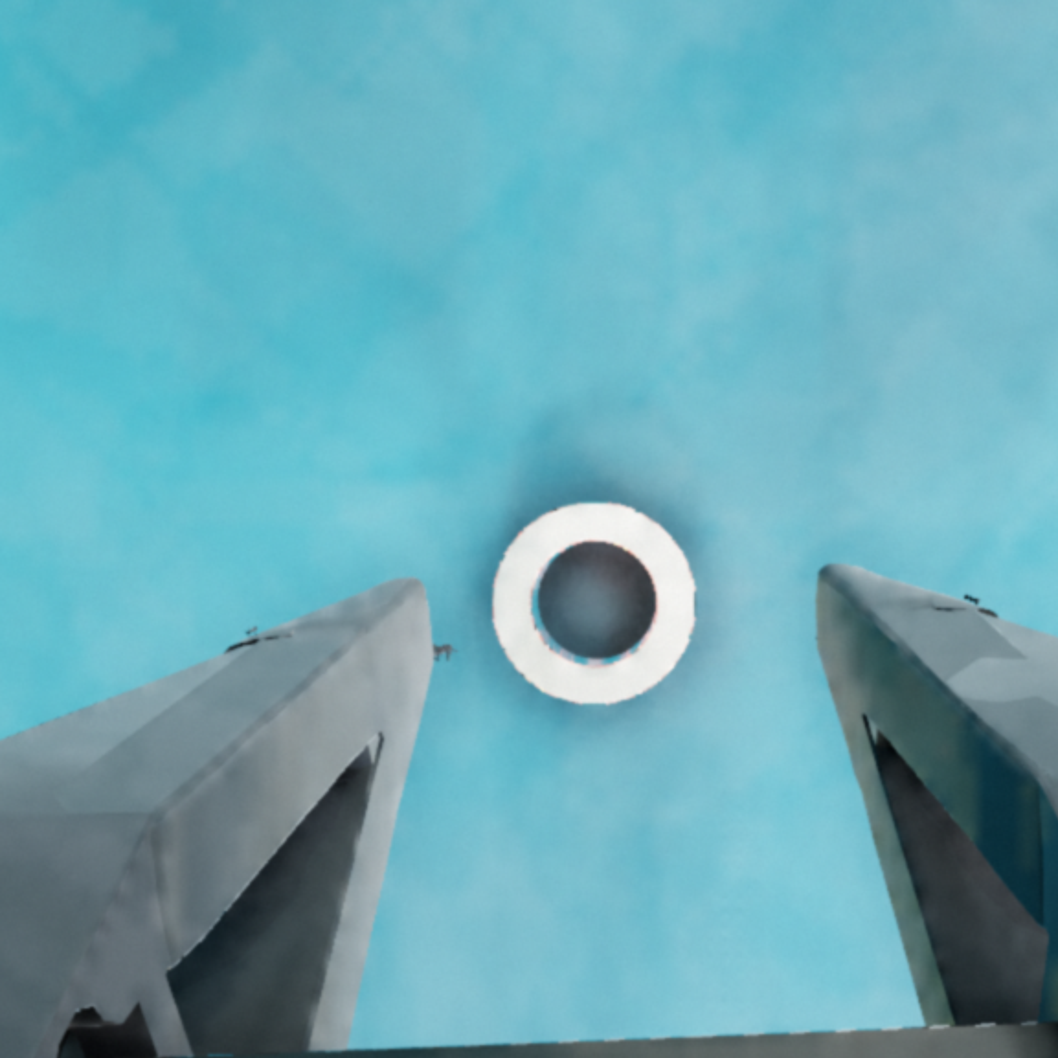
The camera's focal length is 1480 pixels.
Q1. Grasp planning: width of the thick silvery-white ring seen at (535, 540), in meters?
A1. Around 0.025 m across.

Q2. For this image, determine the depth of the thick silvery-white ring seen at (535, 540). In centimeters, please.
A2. Close to 18.0 cm.

